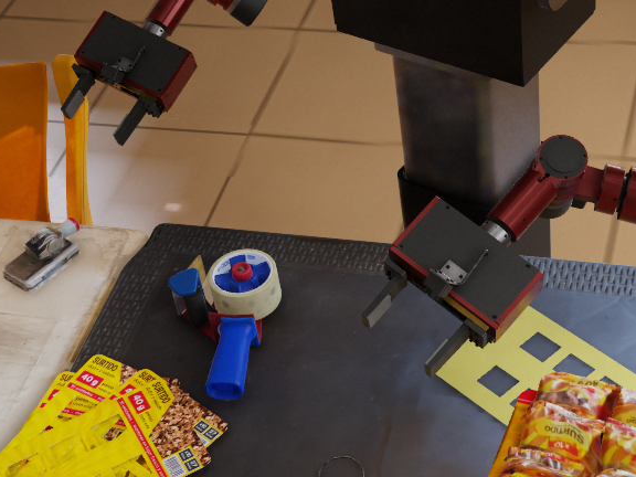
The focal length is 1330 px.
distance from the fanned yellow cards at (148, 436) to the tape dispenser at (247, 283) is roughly twenty-five centimetres
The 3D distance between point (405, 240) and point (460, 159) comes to thirty-five centimetres.
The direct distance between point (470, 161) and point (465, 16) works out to twenty-four centimetres.
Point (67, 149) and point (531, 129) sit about seventy-five centimetres from each other.
